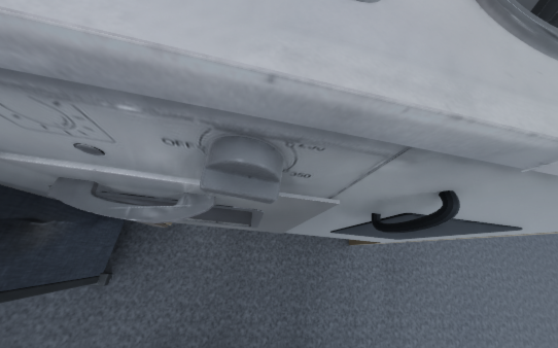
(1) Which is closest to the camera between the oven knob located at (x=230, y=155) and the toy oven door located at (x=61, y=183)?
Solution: the oven knob
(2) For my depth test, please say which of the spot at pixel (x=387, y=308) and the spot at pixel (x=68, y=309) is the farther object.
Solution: the spot at pixel (x=387, y=308)
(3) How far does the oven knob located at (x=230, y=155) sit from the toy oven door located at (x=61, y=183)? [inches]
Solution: approx. 7.0 inches
